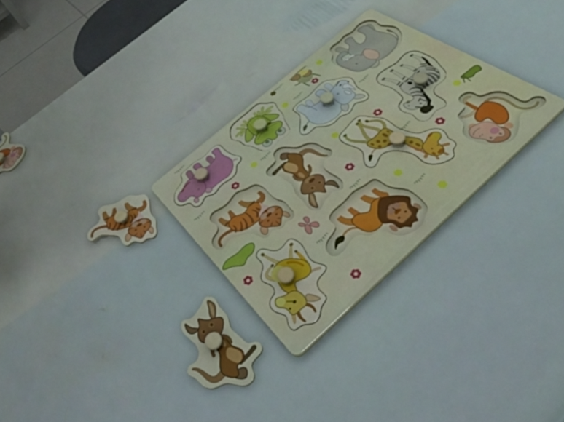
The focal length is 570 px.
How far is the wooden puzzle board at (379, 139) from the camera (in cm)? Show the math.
Actual span ≈ 29.0 cm
Edge pixels: (222, 274), (475, 58)
Span in the image = sqrt((475 - 222)^2 + (274 - 58)^2) = 333 px
Distance = focal length * actual span / span in the image = 570 * 29.0 / 333 = 49.6 cm
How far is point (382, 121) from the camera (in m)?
0.499
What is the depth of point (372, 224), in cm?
44.5
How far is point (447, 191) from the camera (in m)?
0.437
